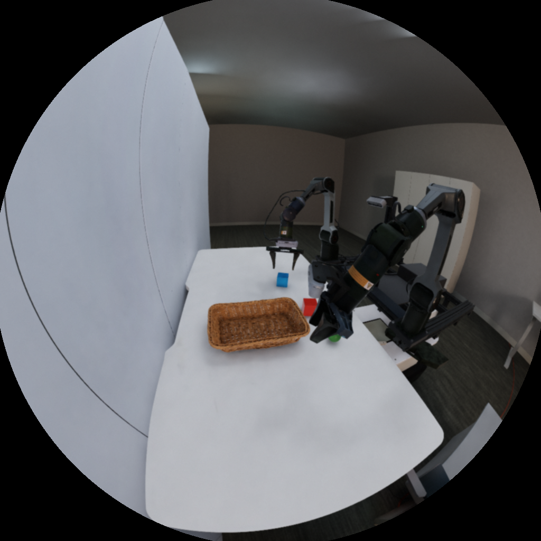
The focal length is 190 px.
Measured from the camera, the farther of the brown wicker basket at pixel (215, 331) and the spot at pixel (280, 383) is the brown wicker basket at pixel (215, 331).
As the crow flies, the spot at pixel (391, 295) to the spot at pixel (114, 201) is 1.014 meters.
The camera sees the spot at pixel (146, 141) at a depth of 0.374 meters.
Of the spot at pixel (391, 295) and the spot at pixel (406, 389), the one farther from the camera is the spot at pixel (391, 295).
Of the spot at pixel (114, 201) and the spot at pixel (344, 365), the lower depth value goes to the spot at pixel (114, 201).
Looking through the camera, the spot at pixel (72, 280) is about 0.157 meters away.
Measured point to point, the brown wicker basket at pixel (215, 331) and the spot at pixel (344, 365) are 0.398 meters apart.
